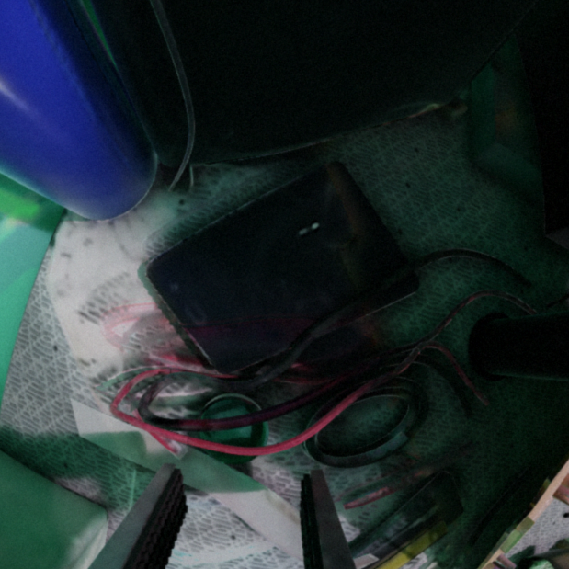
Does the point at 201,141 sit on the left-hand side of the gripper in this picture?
Yes

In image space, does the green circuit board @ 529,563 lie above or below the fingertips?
Below

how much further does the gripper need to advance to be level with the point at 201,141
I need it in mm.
Approx. 28 mm

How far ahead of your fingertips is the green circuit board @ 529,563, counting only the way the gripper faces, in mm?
Approx. 24 mm

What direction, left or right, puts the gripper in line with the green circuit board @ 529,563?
Right

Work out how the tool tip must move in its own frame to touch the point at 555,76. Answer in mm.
184 mm right, 199 mm up, 35 mm forward

